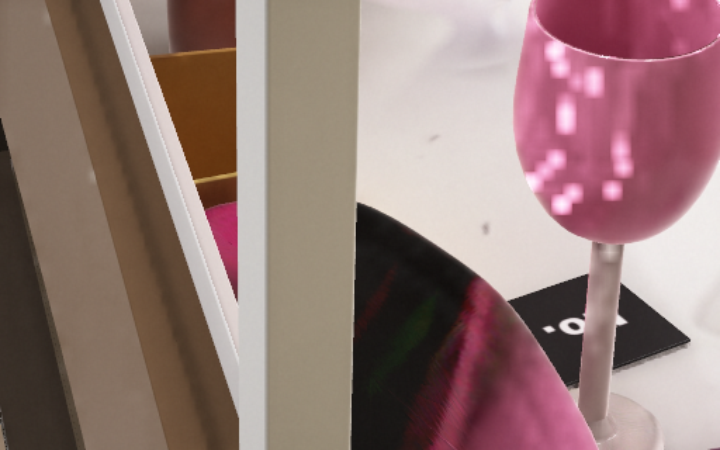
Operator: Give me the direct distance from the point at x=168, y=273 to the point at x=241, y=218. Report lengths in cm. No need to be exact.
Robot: ~13cm
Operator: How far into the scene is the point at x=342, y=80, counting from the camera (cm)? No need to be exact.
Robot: 38cm, roughly.
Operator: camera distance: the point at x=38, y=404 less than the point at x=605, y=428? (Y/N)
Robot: N
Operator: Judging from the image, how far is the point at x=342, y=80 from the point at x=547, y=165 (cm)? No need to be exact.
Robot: Looks like 25cm.
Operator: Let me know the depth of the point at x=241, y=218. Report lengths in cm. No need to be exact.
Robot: Roughly 42cm from the viewpoint.
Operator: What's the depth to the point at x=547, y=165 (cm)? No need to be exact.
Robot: The point at x=547, y=165 sits about 63cm away.
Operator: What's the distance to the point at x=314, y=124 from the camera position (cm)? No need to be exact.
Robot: The point at x=314, y=124 sits about 38cm away.
